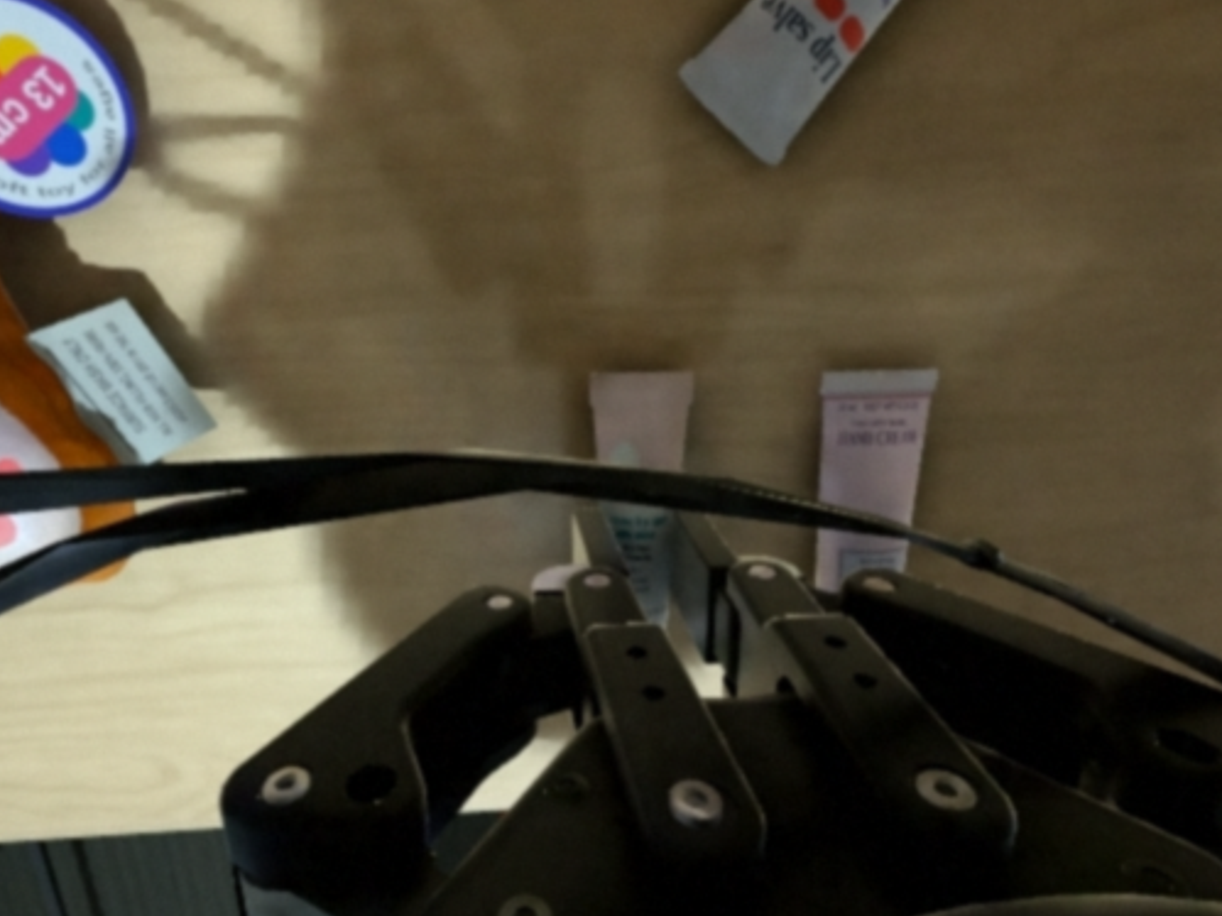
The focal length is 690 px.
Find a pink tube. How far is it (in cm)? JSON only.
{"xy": [853, 424], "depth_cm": 17.0}
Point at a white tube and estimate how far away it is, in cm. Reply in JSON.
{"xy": [811, 1], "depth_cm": 13.6}
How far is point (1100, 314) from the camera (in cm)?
17.2
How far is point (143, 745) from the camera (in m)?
0.196
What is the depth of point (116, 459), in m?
0.137
